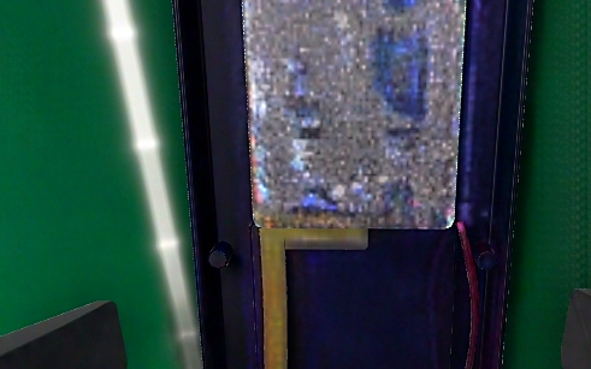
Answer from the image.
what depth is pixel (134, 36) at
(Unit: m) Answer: 0.108 m
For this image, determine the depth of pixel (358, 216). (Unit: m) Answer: 0.102 m
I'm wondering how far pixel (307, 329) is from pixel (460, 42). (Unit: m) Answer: 0.058 m
